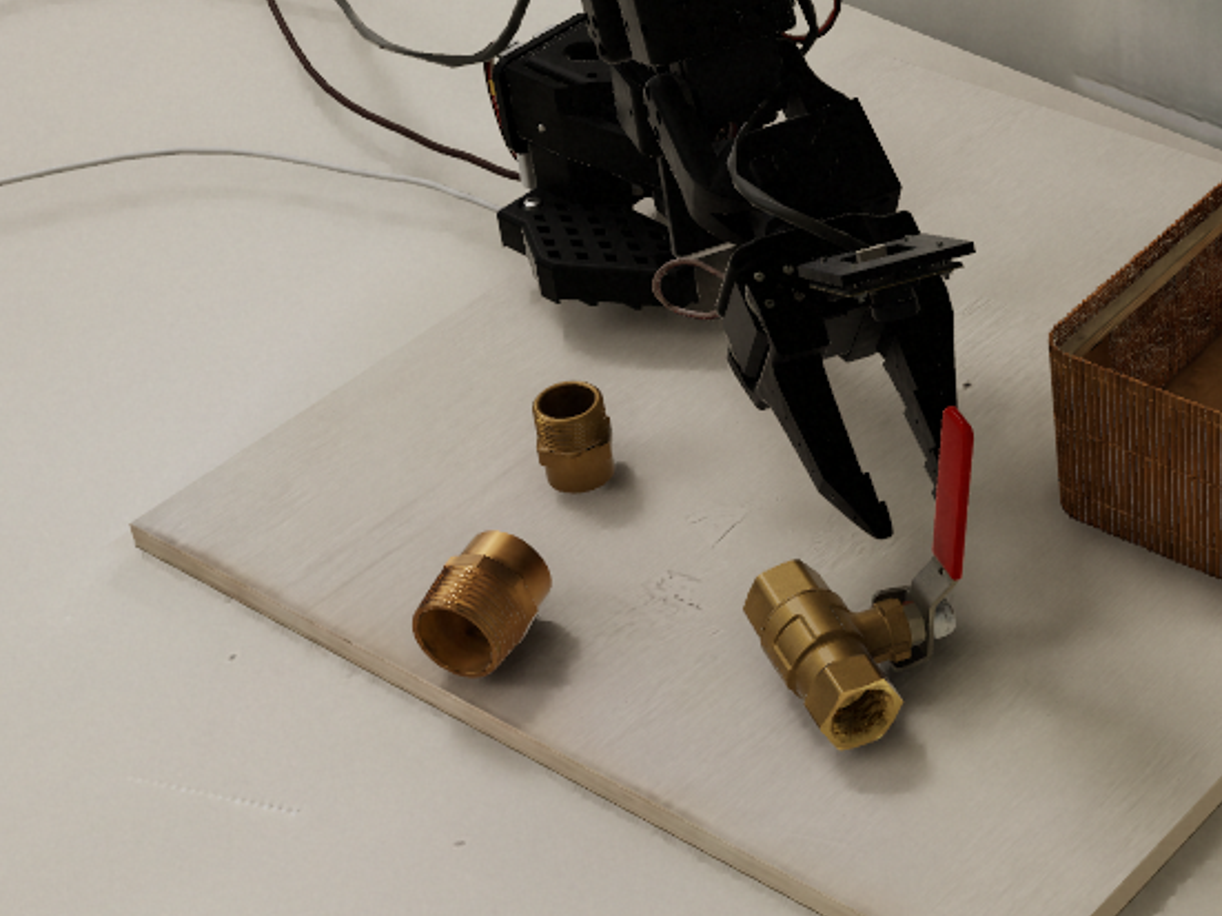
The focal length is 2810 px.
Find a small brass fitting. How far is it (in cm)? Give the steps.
Position in the image: (573, 453)
Edges: (567, 381), (580, 492)
Apparent span = sqrt((580 - 567)**2 + (492 - 381)**2) = 112 px
Actual span ~ 3.9 cm
Distance = focal length * actual span / apparent span = 2810 * 3.9 / 112 = 97.8 cm
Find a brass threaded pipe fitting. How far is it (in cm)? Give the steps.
Position in the image: (475, 608)
Edges: (441, 667), (523, 539)
Apparent span = sqrt((523 - 441)**2 + (667 - 539)**2) = 152 px
Actual span ~ 4.8 cm
Distance = focal length * actual span / apparent span = 2810 * 4.8 / 152 = 88.7 cm
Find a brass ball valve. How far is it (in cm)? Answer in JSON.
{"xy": [841, 642], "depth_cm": 86.1}
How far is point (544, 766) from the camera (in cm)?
87.9
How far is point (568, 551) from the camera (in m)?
0.95
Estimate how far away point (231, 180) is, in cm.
118.5
